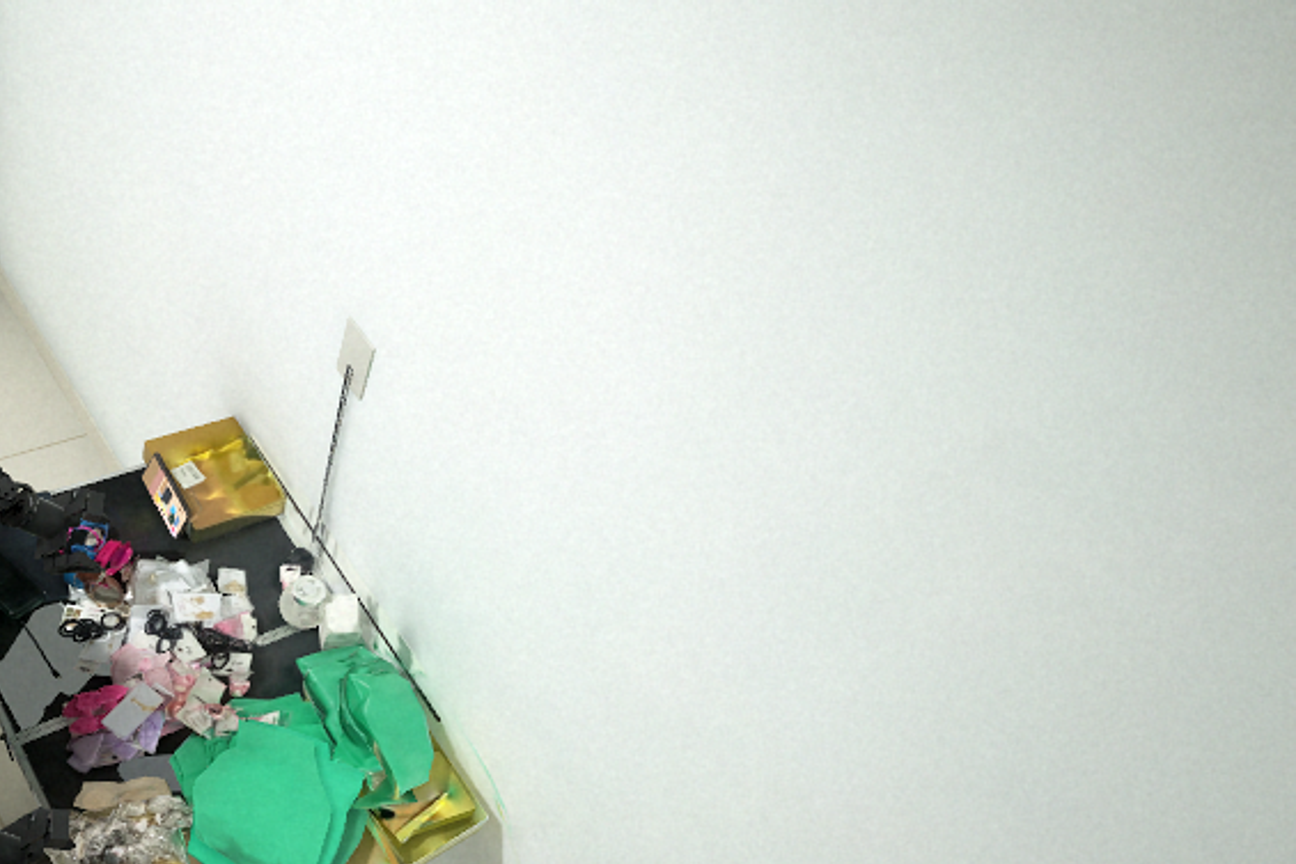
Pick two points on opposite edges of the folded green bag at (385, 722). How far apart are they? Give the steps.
Actual size ≈ 23.4 cm
Endpoints: (380, 669), (395, 804)
Apparent size = √((395 - 380)² + (804 - 669)²) = 136 px
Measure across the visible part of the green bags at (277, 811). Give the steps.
Actual size ≈ 21.6 cm
Endpoints: (195, 784), (327, 828)
Apparent size = √((327 - 195)² + (828 - 784)²) = 139 px
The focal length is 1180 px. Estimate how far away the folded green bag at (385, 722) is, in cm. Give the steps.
Distance = focal length · actual size / apparent size = 1180 · 23.4 / 136 = 203.0 cm
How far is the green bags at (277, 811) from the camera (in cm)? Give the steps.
Distance = focal length · actual size / apparent size = 1180 · 21.6 / 139 = 183.4 cm
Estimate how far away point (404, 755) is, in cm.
194.5
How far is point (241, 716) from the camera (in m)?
1.997
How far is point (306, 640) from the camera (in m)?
2.137
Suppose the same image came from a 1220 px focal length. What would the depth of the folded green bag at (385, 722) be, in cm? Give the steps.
Distance = focal length · actual size / apparent size = 1220 · 23.4 / 136 = 209.9 cm
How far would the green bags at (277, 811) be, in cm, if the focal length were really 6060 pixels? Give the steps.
Distance = focal length · actual size / apparent size = 6060 · 21.6 / 139 = 941.7 cm
